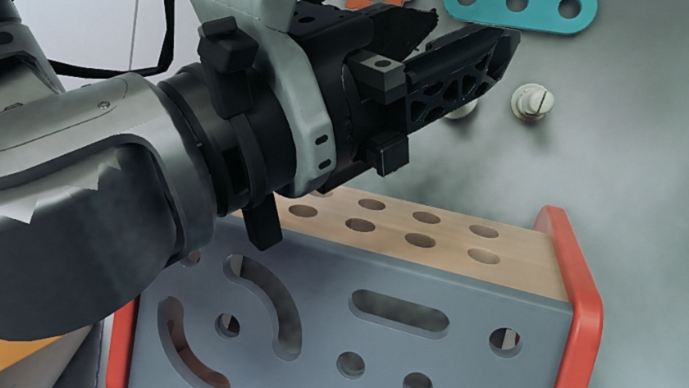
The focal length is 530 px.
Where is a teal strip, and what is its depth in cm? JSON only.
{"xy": [492, 5], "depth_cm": 37.7}
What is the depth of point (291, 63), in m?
0.155
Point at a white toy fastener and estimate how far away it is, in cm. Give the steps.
Pixel: (524, 98)
Edges: (516, 117), (545, 88)
Size in the image = √((545 - 516)² + (117 - 88)²) = 41 px
Real size ≈ 2.8 cm
Depth = focal length · real size / size in the image = 530 · 2.8 / 41 = 36.2 cm
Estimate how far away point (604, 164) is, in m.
0.374
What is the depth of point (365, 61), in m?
0.169
